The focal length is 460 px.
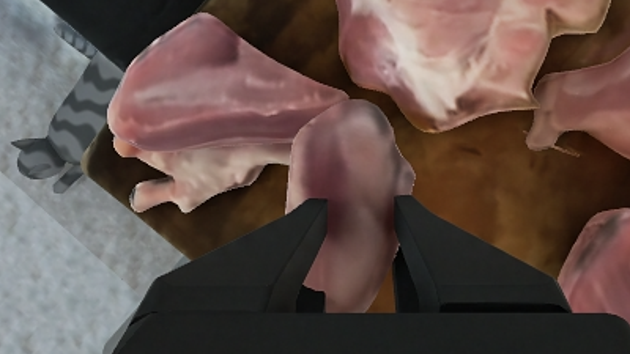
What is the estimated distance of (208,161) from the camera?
203mm

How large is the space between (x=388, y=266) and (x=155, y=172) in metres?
0.13

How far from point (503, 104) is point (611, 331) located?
137mm

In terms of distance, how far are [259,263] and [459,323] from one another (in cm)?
3.4

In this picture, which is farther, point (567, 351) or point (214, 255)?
point (214, 255)

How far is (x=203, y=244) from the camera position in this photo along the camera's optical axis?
0.704 feet

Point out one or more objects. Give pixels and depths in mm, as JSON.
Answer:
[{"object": "pink pork slab", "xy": [465, 19], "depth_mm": 167}]

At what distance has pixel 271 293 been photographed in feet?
0.23

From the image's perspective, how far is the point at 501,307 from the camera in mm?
63

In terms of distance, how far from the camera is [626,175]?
18.5cm

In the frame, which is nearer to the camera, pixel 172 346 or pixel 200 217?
pixel 172 346

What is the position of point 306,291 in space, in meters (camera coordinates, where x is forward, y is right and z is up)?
(0.125, -0.002, -0.030)

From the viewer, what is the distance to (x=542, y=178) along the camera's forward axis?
0.19 m

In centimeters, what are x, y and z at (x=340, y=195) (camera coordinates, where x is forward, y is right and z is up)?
(12.2, 0.7, -0.5)

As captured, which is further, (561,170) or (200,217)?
(200,217)

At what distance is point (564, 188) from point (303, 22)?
0.14 metres

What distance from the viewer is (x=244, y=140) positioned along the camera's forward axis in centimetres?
19.3

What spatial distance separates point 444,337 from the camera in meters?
0.06
